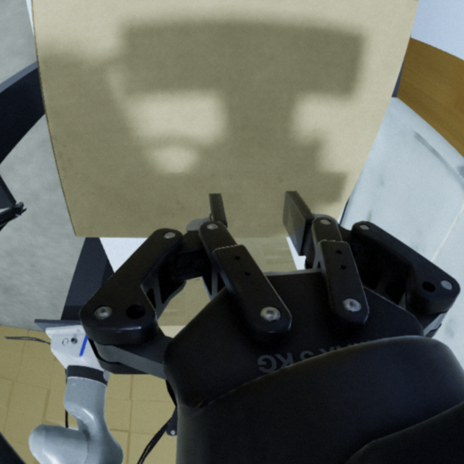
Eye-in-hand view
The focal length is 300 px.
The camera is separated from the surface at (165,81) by one hundred fifty-three millimetres.
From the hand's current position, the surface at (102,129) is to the left.
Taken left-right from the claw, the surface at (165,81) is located fifty-one millimetres to the left.
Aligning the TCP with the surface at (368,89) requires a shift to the right.
